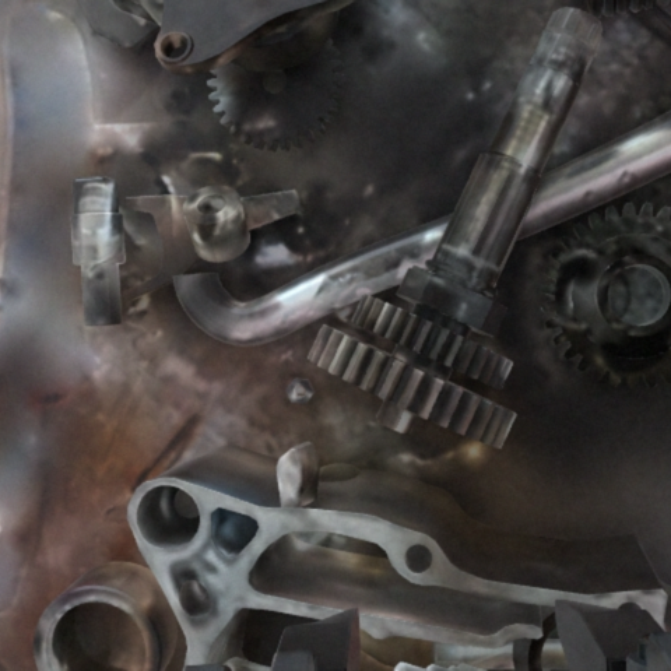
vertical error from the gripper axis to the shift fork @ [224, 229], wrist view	Up 9 cm.
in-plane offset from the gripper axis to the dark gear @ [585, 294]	Right 4 cm / up 7 cm.
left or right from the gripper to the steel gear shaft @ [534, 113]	Right.
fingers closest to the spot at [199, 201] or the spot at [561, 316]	The spot at [561, 316].
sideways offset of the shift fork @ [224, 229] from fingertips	Left 7 cm.
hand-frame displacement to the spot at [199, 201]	Left 7 cm / up 10 cm / forward 9 cm.
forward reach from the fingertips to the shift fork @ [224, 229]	9 cm.
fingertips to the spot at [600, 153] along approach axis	8 cm.
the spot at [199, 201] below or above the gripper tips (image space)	Above.
